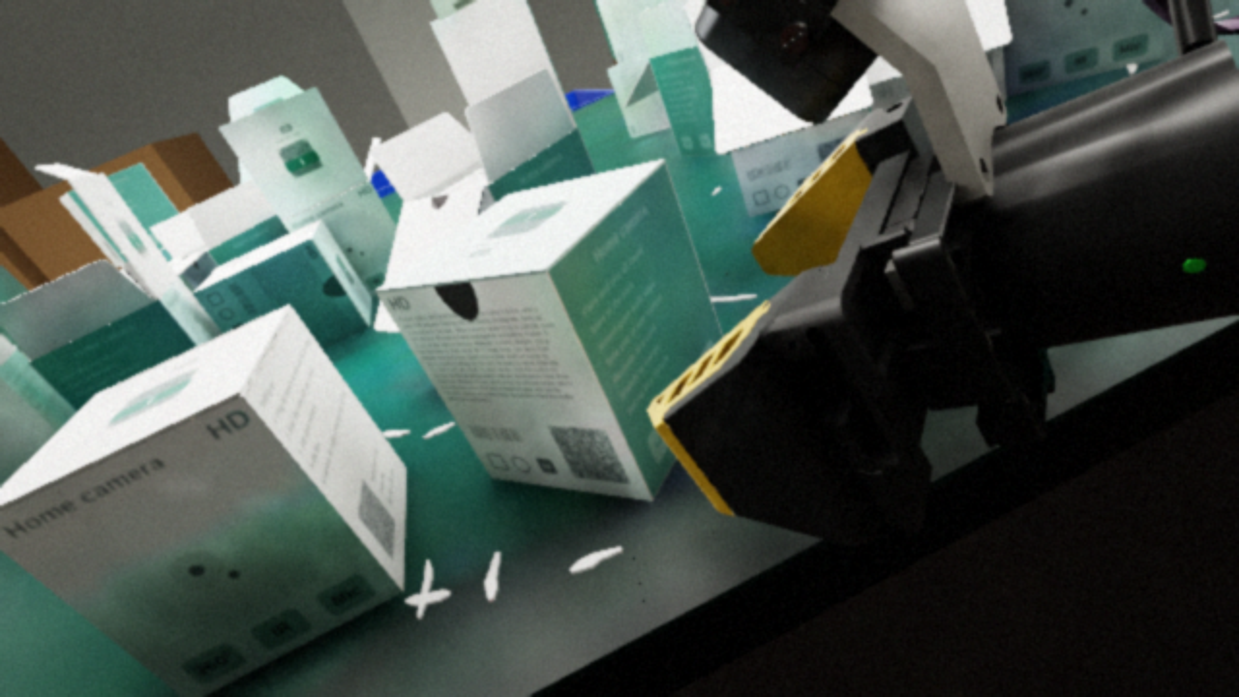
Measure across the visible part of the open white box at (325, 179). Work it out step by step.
True span ≈ 8.7 cm
Opposite edges: (276, 214), (357, 158)
Apparent span = √((357 − 276)² + (214 − 158)²) = 98 px
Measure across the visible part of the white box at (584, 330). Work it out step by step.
True span ≈ 13.4 cm
Opposite edges: (503, 199), (670, 468)
Apparent span = √((670 − 503)² + (468 − 199)²) = 317 px
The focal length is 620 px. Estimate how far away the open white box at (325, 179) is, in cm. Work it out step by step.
Distance = focal length × true span / apparent span = 620 × 8.7 / 98 = 55.0 cm
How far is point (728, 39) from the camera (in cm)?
15.1
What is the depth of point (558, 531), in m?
0.24
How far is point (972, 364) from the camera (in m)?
0.13
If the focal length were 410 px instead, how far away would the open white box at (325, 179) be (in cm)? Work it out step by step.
Distance = focal length × true span / apparent span = 410 × 8.7 / 98 = 36.4 cm
